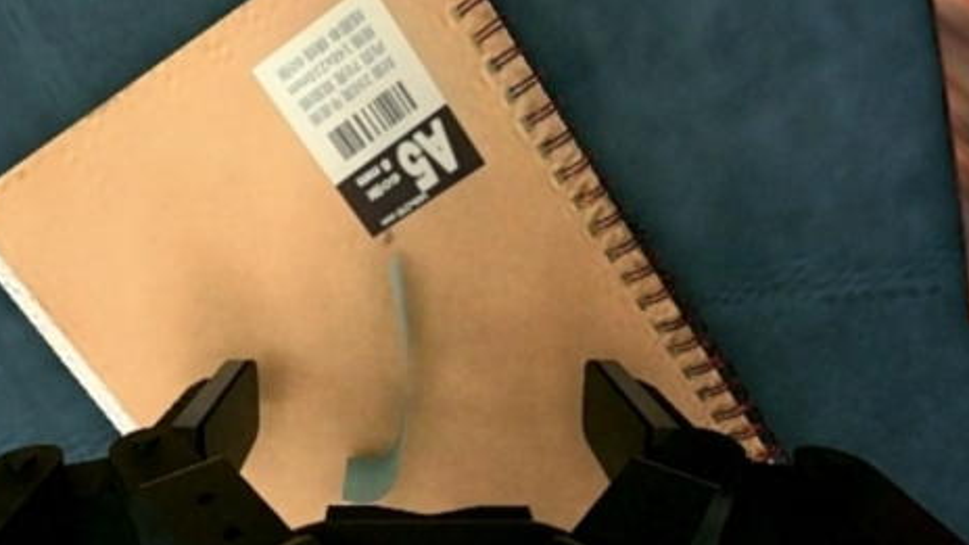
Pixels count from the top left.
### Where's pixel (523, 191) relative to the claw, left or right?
right

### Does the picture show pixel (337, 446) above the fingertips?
no

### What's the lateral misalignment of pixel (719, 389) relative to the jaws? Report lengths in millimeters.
right by 86

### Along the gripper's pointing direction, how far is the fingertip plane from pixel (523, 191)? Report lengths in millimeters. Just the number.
8

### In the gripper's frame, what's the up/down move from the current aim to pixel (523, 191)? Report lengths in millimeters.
up by 52

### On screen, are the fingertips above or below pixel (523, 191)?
below

